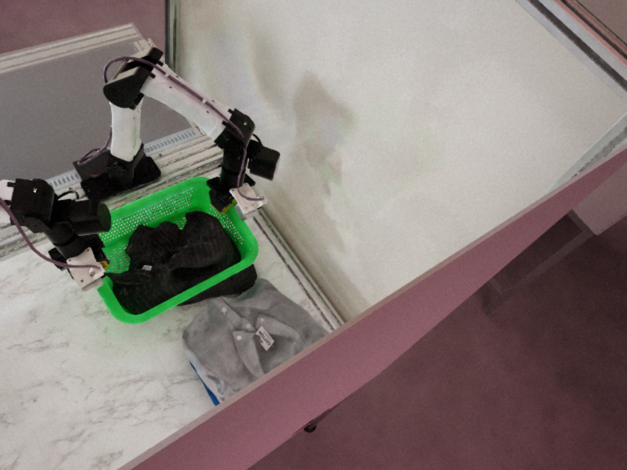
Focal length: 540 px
Checking the spot at <356, 155> against the spot at <211, 164>, the one with less depth is the spot at <356, 155>.
Looking through the camera, the spot at <304, 304> is about 4.6 ft away.
In this image, the depth of the spot at <197, 383> is roughly 4.1 ft.
The spot at <184, 382> appears at a camera distance of 4.1 ft.
The distance from the camera to the spot at <67, 453> is 3.7 ft.
